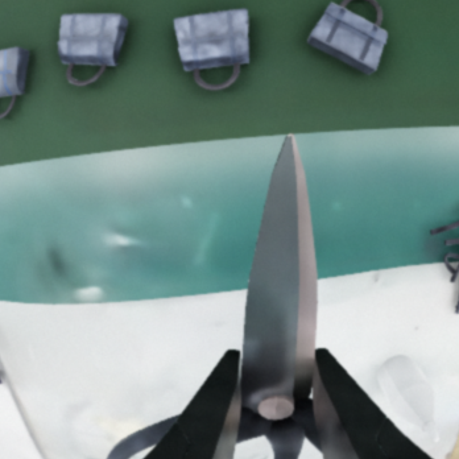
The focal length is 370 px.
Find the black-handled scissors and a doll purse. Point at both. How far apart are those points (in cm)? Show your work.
Black-handled scissors: pixel (271, 360), depth ~ 9.5 cm
Doll purse: pixel (220, 49), depth ~ 21.3 cm
Gap across the image ~ 13.5 cm
Depth gap = 21.3 - 9.5 = 11.8 cm
Total distance = sqrt(gap across the image**2 + depth gap**2) = sqrt(13.5**2 + 11.8**2) = 17.9 cm
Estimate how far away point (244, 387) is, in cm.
9.9
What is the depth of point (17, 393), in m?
0.262
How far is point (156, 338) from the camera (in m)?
0.253
